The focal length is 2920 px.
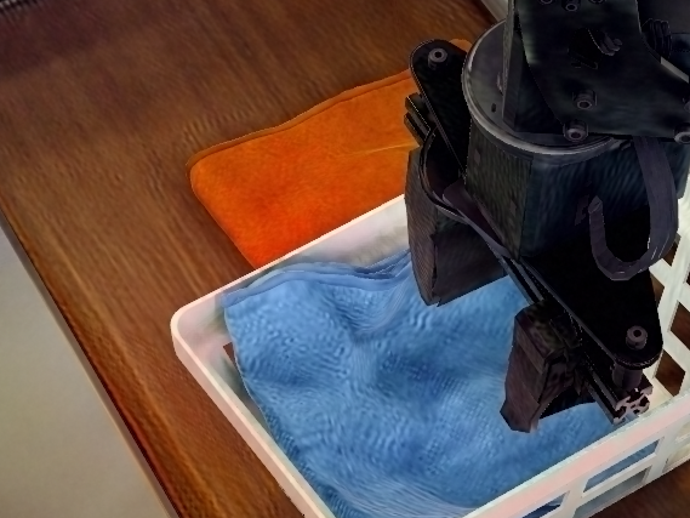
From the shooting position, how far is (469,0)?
0.93 metres

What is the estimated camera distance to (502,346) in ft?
2.69

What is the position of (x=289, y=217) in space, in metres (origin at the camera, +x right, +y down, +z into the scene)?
(-0.016, -0.012, 0.851)

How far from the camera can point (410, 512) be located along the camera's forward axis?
2.522 feet

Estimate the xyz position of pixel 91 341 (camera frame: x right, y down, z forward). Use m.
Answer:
(-0.074, 0.024, 0.847)

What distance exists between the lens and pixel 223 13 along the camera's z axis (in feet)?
3.06

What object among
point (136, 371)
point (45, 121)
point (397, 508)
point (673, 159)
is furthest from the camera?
point (45, 121)

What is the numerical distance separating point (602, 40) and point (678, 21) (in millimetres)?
24

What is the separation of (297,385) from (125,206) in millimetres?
123

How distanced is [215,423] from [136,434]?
2.2 cm

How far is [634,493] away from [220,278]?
14.3 centimetres

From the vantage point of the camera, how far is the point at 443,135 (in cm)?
68.4

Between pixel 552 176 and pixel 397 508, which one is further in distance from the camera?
pixel 397 508

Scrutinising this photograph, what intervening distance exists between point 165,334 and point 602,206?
23.5 cm

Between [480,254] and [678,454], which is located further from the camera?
[678,454]

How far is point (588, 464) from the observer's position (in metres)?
0.74

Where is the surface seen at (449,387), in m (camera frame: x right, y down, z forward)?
(0.029, 0.035, 0.802)

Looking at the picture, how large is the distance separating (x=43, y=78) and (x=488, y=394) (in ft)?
0.66

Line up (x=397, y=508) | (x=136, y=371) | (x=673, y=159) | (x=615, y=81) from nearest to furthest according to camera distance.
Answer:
1. (x=615, y=81)
2. (x=673, y=159)
3. (x=397, y=508)
4. (x=136, y=371)

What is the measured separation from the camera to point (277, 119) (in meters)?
0.90

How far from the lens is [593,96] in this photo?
60.5 centimetres

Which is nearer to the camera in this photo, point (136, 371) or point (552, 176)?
point (552, 176)

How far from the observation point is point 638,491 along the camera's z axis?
80.4 centimetres
